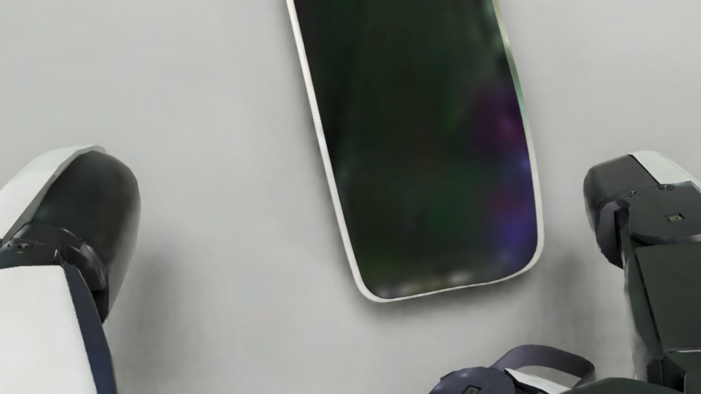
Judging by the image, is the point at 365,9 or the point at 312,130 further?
the point at 312,130

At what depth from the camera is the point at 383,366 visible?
23.2cm

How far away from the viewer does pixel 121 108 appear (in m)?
0.233

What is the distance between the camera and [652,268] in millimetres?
128

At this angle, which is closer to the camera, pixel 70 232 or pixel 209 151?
pixel 70 232

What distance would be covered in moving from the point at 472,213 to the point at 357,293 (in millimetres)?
47

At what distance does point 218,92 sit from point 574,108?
0.339 ft

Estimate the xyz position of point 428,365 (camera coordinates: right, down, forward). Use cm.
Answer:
(2.3, 4.9, 23.2)

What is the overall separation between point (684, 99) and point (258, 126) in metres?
0.124

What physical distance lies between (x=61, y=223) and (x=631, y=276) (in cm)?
9.9

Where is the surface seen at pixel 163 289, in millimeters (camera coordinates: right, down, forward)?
(-54, 27, 232)

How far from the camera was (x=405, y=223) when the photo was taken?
0.668 feet

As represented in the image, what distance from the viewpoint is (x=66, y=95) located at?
9.19 inches

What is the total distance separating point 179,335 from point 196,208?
3.7cm

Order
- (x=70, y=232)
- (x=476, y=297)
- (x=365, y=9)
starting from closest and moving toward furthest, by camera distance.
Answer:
(x=70, y=232) → (x=365, y=9) → (x=476, y=297)

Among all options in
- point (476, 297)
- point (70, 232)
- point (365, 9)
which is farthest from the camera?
point (476, 297)

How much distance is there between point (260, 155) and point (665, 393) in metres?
0.158

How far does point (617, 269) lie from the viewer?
0.760ft

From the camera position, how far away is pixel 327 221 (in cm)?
23.2

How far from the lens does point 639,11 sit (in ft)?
0.764

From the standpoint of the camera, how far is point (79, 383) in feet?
0.346

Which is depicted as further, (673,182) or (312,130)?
(312,130)

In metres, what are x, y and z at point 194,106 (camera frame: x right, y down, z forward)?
(-0.045, -0.026, 0.233)
